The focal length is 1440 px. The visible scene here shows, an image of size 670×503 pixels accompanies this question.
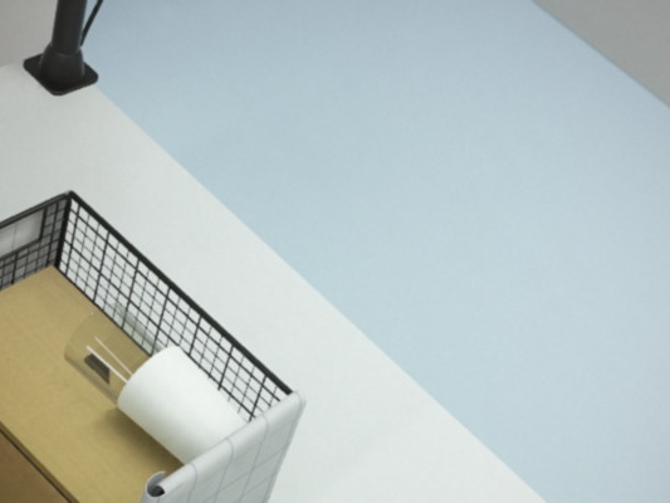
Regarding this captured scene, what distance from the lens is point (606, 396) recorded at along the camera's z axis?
2702 mm

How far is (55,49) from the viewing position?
1724 mm

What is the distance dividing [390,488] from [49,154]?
563 millimetres

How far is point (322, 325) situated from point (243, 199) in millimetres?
1272

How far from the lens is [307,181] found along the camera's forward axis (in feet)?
9.56

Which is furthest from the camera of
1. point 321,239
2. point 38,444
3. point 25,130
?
point 321,239

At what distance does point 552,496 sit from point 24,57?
1329 millimetres

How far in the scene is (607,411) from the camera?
267.5 centimetres

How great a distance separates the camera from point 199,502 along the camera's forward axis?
1.15m

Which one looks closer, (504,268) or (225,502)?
(225,502)

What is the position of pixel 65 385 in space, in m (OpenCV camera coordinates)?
(-0.231, 0.115, 1.235)

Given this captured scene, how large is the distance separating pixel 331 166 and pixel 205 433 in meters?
1.83

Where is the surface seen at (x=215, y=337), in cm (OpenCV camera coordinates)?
(-12.7, 9.1, 152.6)

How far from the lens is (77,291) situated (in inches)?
51.76

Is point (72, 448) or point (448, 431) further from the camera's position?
point (448, 431)

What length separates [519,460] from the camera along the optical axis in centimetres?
253.3

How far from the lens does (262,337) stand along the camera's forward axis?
5.064 feet
